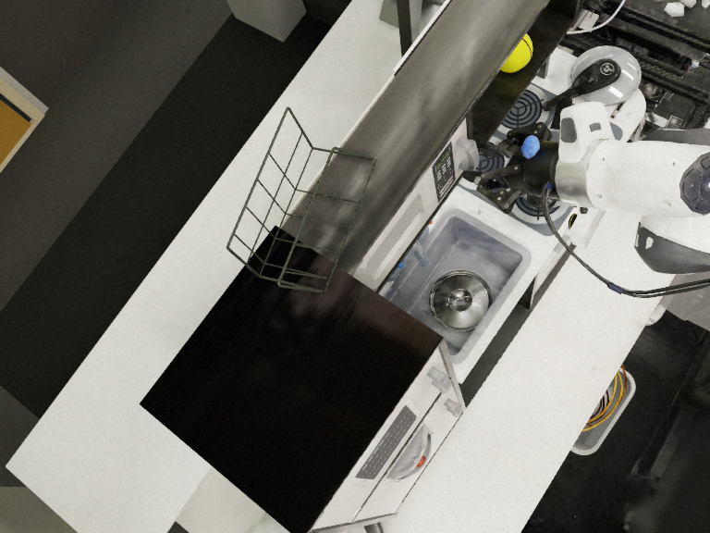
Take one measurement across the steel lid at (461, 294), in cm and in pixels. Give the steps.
Actual size ≈ 11.9 cm
Opposite edges: (441, 324), (476, 274)
Apparent size = sqrt((476 - 441)^2 + (324 - 274)^2) = 61 px
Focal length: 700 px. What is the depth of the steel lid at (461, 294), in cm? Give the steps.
Depth = focal length * actual size / apparent size = 700 * 11.9 / 61 = 136.6 cm
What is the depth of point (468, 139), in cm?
104.5
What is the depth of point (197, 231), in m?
1.461
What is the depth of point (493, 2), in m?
1.016
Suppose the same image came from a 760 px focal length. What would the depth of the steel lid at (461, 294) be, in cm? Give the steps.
Depth = focal length * actual size / apparent size = 760 * 11.9 / 61 = 148.3 cm
